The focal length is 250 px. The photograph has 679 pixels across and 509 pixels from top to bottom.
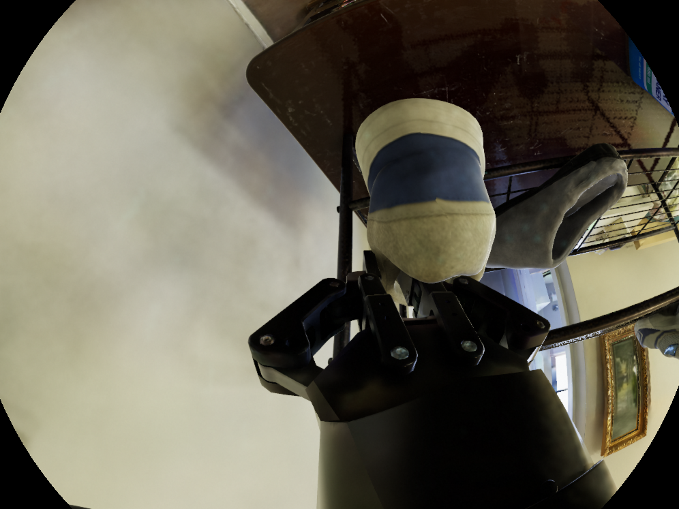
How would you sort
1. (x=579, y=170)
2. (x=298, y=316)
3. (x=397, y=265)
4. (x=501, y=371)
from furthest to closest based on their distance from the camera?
(x=579, y=170), (x=397, y=265), (x=298, y=316), (x=501, y=371)

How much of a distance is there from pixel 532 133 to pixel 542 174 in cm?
12.3

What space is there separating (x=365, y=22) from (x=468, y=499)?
13.73 inches

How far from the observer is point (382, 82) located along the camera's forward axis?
274mm

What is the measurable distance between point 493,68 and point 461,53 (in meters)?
0.052

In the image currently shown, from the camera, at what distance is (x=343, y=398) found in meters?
0.066

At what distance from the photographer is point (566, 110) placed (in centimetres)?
23.9

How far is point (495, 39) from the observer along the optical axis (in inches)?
7.30

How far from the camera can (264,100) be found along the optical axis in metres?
0.300

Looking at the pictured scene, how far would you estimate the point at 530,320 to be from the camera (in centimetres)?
8.8

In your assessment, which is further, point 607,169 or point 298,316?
point 607,169

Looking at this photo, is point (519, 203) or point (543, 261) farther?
point (519, 203)

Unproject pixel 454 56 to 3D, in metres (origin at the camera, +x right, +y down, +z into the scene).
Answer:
(0.144, -0.247, 0.223)

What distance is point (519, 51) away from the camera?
18.8 centimetres

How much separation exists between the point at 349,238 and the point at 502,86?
1.009 ft

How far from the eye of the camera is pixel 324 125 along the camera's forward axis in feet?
1.127

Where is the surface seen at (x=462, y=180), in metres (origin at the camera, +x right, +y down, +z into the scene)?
(0.060, -0.036, 0.109)
